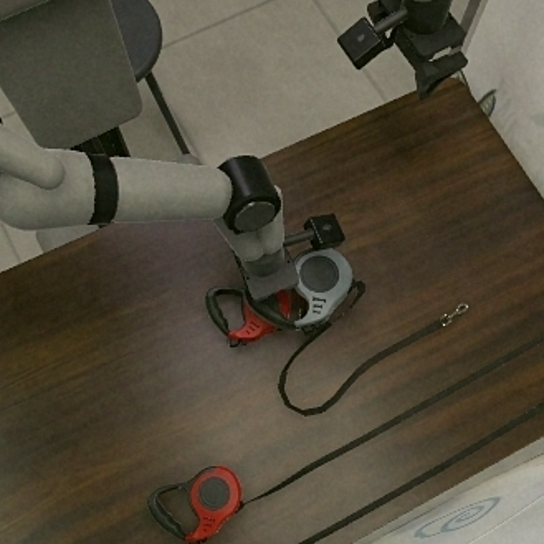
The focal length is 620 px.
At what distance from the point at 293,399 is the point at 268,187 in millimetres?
382

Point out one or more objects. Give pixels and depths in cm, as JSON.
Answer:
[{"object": "red retractable leash", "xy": [204, 495], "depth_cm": 83.1}, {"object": "grey retractable leash", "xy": [329, 283], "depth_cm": 87.7}]

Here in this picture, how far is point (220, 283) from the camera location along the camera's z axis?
3.215 feet

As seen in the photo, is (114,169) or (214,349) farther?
(214,349)

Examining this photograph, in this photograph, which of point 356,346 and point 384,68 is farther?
point 384,68

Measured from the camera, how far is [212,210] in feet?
2.082

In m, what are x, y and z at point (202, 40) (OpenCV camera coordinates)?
(-0.222, -0.735, 2.073)

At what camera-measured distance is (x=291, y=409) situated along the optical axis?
35.50 inches

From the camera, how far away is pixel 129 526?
847mm

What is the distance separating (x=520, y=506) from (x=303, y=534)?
330 millimetres

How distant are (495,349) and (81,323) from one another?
2.076 ft

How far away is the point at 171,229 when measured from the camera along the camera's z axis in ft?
3.326

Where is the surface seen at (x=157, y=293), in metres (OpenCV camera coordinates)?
(-0.177, 0.034, 0.974)

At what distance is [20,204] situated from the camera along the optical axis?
1.722 ft

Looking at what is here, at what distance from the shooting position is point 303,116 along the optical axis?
1971mm

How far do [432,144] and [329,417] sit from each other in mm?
497

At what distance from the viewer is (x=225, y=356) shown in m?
0.937

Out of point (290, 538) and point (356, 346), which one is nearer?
point (290, 538)
